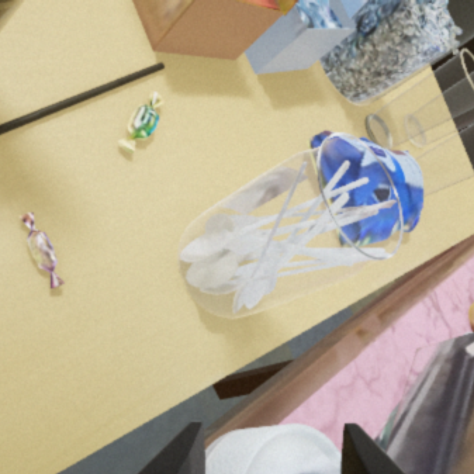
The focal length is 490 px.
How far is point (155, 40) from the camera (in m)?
0.44
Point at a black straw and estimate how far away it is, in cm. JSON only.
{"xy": [23, 118], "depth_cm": 33.6}
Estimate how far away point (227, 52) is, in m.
0.50
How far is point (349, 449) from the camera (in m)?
0.10
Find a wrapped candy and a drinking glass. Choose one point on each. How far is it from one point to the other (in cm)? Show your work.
Wrapped candy: at (45, 246), depth ~ 31.7 cm
Drinking glass: at (438, 168), depth ~ 66.1 cm
Offset in the image plane ~ 38.9 cm
Depth offset = 66.1 - 31.7 = 34.4 cm
Total distance = sqrt(offset in the image plane**2 + depth offset**2) = sqrt(38.9**2 + 34.4**2) = 51.9 cm
